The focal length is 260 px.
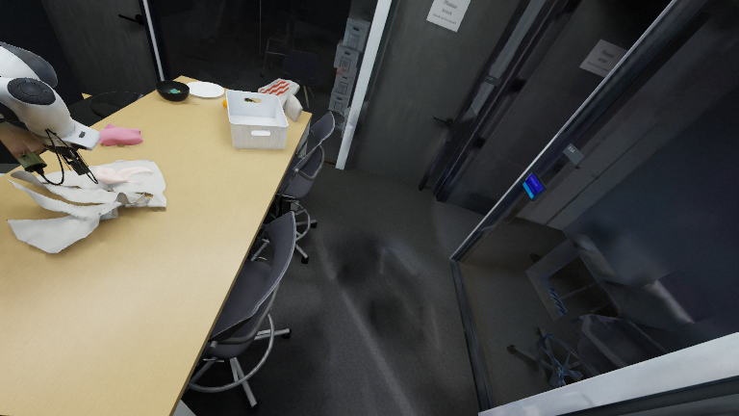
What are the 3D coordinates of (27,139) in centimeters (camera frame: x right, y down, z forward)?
(-92.3, -18.6, 70.8)

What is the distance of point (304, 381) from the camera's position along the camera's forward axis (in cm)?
162.8

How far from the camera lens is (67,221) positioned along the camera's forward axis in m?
0.905

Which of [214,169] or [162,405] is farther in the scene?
[214,169]

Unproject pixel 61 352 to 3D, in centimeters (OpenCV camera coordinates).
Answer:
(-80.3, 37.7, 68.3)

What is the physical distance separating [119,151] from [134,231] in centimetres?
50.6

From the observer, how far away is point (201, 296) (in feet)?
2.866

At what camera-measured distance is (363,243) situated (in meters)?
2.552

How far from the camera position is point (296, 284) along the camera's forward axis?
2057 mm

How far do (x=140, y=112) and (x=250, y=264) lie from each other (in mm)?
1052

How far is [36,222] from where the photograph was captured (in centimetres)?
87.0

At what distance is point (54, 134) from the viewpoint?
0.677 meters

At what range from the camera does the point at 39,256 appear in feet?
2.695

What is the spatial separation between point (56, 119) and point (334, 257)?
1.860 meters

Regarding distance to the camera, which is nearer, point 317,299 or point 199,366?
point 199,366

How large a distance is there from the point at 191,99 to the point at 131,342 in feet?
4.837

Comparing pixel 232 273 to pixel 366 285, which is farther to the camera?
pixel 366 285
